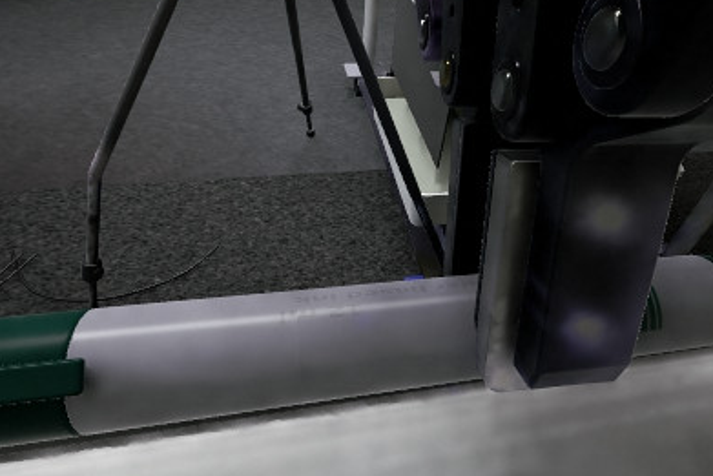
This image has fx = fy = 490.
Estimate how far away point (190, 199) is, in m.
1.093
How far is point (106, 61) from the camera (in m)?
1.504
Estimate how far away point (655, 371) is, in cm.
13.6
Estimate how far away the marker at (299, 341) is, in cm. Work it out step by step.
Actual size ~ 5.4 cm
Endpoints: (84, 372), (474, 317)
Apparent size = sqrt((474 - 84)**2 + (372 - 317)**2) = 394 px
Depth = focal length * actual size / apparent size = 490 * 5.4 / 394 = 6.7 cm
